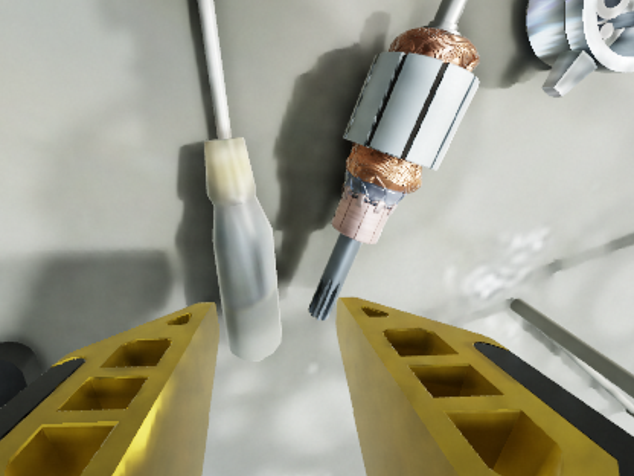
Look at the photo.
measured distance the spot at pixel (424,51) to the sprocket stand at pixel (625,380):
169 millimeters.
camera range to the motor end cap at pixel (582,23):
112 millimeters.
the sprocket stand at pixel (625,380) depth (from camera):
168 millimeters.
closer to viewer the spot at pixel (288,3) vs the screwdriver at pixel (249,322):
The spot at pixel (288,3).
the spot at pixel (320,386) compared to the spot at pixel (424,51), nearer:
The spot at pixel (424,51).
